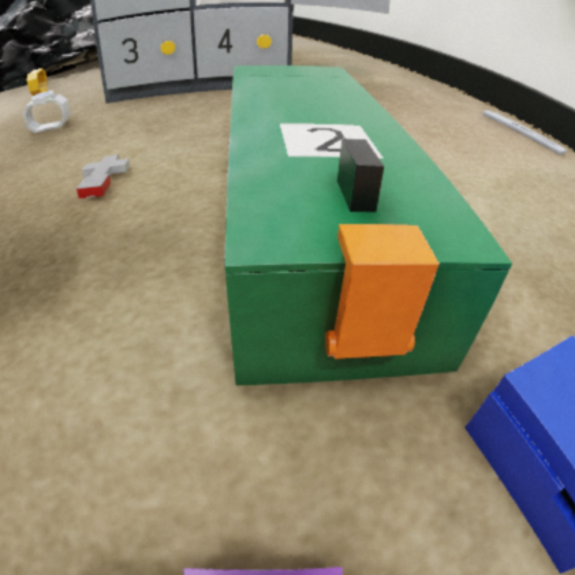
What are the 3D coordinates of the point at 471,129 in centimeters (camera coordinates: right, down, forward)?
(19.5, -17.0, 38.7)

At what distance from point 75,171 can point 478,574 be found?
0.339 m

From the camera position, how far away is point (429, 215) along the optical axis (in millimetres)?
133

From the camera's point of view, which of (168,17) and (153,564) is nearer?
(153,564)

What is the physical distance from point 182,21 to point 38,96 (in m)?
0.168

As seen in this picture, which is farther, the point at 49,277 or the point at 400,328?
the point at 49,277

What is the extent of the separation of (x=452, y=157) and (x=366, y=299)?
264mm

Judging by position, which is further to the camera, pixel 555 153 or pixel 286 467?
pixel 555 153

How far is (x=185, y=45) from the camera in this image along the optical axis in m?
0.388

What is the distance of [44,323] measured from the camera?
0.541 ft

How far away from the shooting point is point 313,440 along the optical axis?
0.430ft

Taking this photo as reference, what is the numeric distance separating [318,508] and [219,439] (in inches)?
1.60

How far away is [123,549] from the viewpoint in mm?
98

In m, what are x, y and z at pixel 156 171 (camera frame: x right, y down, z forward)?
(-0.091, -0.083, 0.274)

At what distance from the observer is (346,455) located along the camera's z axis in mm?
127

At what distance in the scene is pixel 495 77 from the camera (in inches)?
17.94

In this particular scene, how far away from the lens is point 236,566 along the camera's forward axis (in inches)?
3.87
